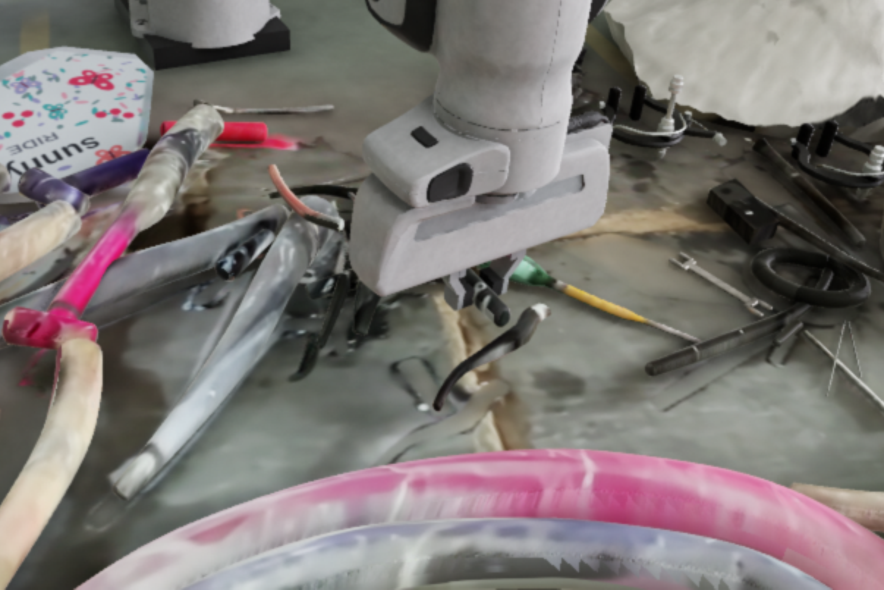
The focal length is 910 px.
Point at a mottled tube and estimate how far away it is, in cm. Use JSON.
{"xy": [157, 176], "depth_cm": 78.1}
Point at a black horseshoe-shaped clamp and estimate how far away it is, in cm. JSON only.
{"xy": [678, 129], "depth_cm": 99.0}
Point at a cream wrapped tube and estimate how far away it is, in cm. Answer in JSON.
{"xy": [34, 235], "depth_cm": 72.8}
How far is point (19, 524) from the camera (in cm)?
53.2
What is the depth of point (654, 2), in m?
1.192
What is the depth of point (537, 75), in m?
0.531
